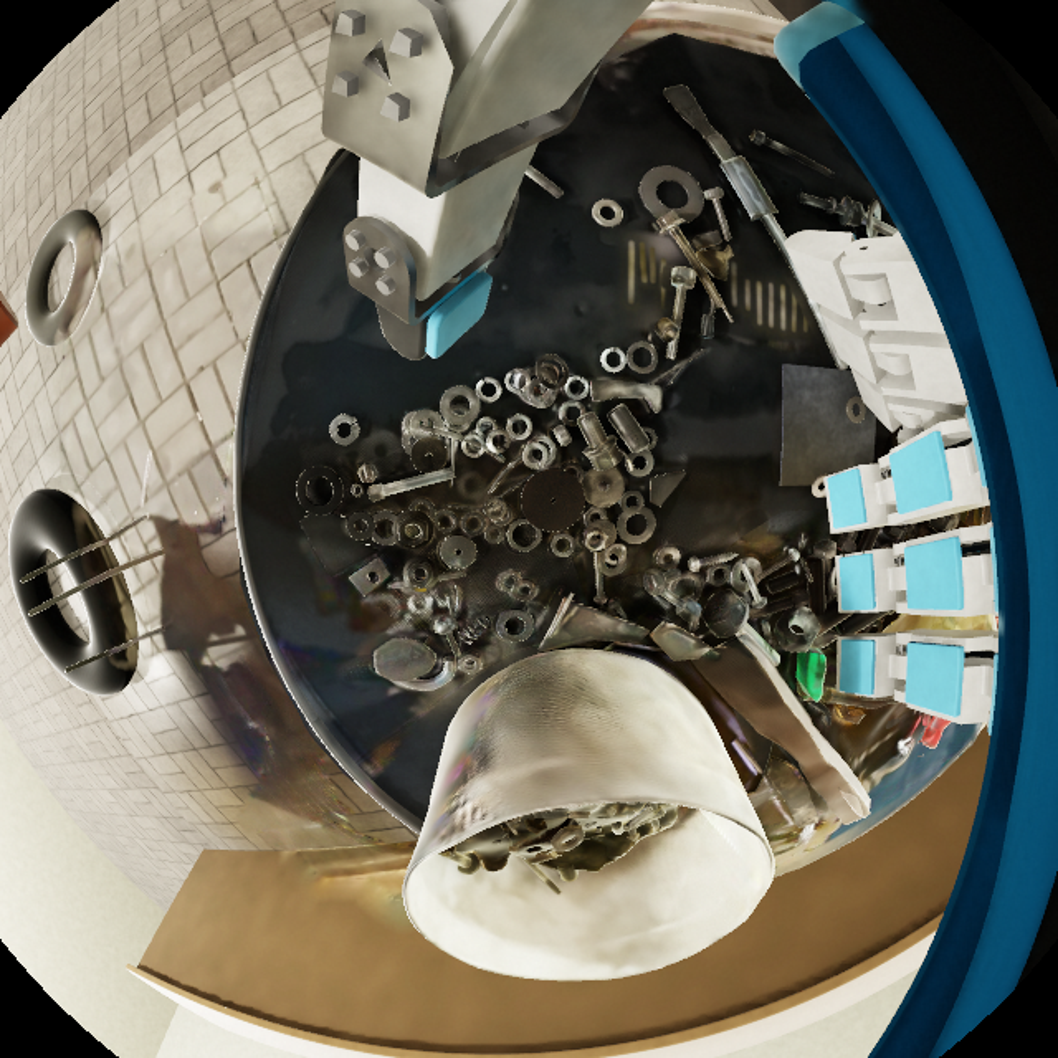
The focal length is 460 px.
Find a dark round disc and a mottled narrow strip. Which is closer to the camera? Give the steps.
Dark round disc: pixel (566, 483), depth ≈ 18.6 cm
Mottled narrow strip: pixel (795, 795), depth ≈ 22.2 cm
Comparison: 18.6 < 22.2
Closer: dark round disc
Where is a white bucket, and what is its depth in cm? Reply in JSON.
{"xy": [662, 915], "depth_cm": 17.6}
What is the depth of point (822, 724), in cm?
22.0
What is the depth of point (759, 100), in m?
0.13
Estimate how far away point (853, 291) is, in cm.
11.1
